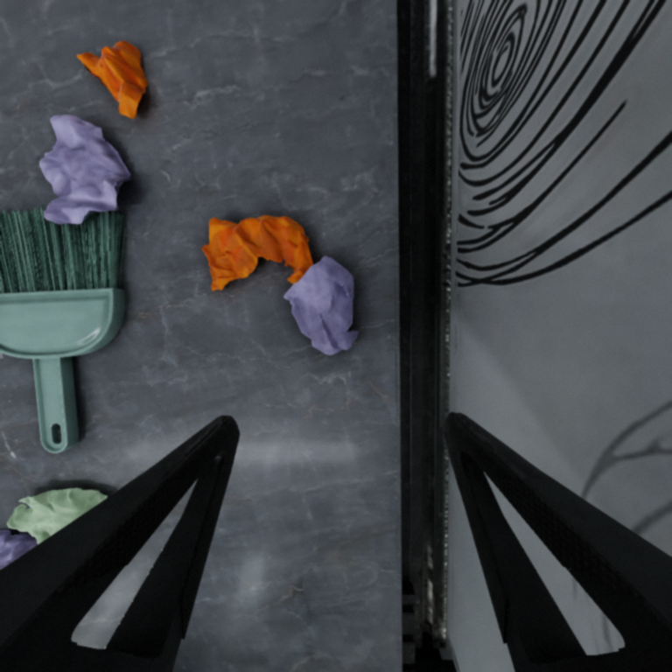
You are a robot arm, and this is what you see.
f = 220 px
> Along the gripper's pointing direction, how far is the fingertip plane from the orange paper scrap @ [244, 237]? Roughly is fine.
10 centimeters.
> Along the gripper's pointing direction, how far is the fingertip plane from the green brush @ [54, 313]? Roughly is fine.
9 centimeters.
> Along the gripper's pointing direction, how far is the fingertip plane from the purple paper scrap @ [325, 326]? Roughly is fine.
8 centimeters.
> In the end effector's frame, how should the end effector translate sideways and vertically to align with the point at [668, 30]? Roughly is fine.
Go 11 centimeters to the right and 14 centimeters up.
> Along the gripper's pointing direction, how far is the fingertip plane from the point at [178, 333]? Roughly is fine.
9 centimeters.
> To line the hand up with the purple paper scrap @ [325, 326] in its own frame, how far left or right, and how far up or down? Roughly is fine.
1 centimeter left; 1 centimeter up.
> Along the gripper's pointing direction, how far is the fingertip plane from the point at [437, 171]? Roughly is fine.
19 centimeters.
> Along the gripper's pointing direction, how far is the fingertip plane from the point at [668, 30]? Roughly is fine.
5 centimeters.
